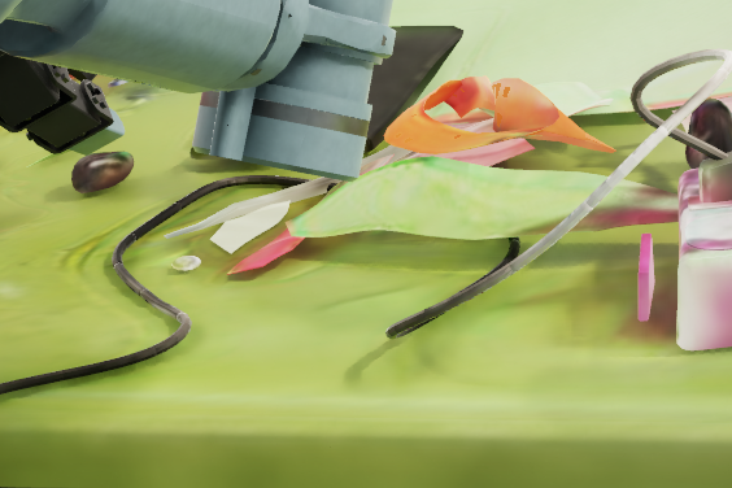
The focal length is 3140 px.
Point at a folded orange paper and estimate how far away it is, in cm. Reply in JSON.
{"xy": [514, 96], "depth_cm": 126.6}
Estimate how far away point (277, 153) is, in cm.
112.5
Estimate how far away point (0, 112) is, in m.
1.309
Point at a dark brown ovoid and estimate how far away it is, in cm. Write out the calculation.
Location: (100, 165)
Edge pixels: (71, 176), (133, 165)
Apparent size = √((133 − 71)² + (176 − 165)²) = 63 px
Actual size ≈ 2.9 cm
Depth = focal length × actual size ÷ apparent size = 3140 × 2.9 ÷ 63 = 144.5 cm
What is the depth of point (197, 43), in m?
1.040
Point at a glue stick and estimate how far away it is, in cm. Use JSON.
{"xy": [243, 207], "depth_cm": 135.7}
